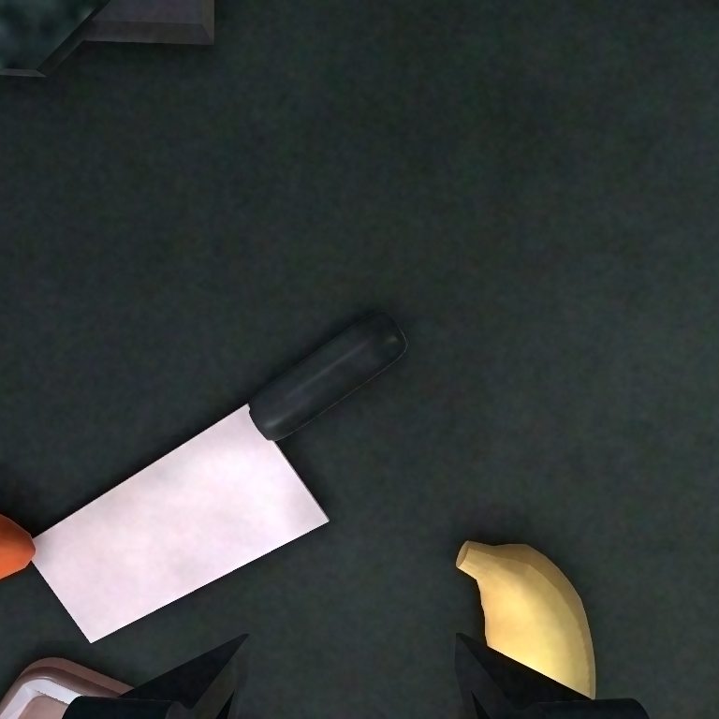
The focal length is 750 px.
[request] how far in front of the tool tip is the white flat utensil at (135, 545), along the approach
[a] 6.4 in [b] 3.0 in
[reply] [b] 3.0 in
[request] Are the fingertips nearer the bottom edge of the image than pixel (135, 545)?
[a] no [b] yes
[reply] [b] yes
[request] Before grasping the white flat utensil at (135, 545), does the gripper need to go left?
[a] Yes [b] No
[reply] [a] Yes
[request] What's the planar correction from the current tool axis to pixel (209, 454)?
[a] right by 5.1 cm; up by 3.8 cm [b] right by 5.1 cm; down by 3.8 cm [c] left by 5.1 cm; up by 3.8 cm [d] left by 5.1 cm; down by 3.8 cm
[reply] [c] left by 5.1 cm; up by 3.8 cm
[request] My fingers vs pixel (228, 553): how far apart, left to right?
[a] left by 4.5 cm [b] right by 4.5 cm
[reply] [a] left by 4.5 cm
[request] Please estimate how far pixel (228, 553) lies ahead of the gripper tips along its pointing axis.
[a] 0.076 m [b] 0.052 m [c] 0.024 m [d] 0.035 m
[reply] [a] 0.076 m
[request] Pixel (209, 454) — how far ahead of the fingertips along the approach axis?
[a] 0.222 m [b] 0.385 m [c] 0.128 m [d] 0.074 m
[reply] [d] 0.074 m
